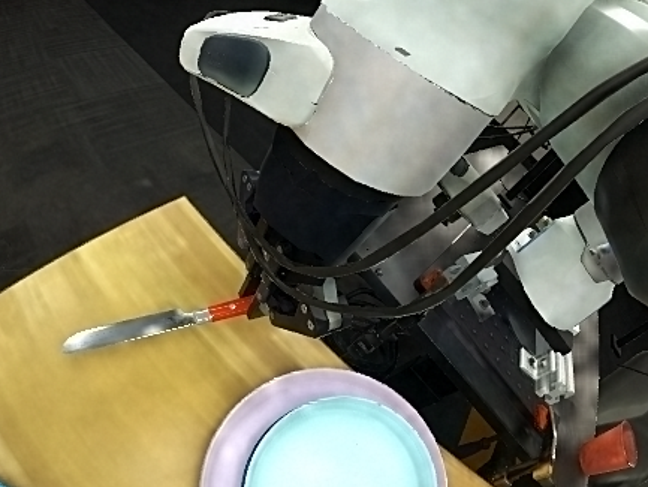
<question>farther from camera: the red plastic cup @ x=600, y=457 or the knife @ x=142, y=322?</question>
<answer>The red plastic cup.</answer>
<question>Depth estimate for the spot at x=460, y=140, please. Write numbers in words.</question>
<answer>Eleven centimetres.</answer>
<question>Which one is more distant from the lens: the spot at x=303, y=191 or the spot at x=639, y=209?</question>
<answer>The spot at x=303, y=191.</answer>
<question>Give me the range from the camera to the spot at x=252, y=480. Write numbers in words.</question>
<answer>Twenty-one centimetres.</answer>
<question>Identify the one closer to the camera: the spot at x=469, y=12 or the spot at x=461, y=164.</question>
<answer>The spot at x=469, y=12.</answer>
<question>Estimate the camera's range to the spot at x=273, y=182. Write numbers in words.</question>
<answer>Fifteen centimetres.</answer>
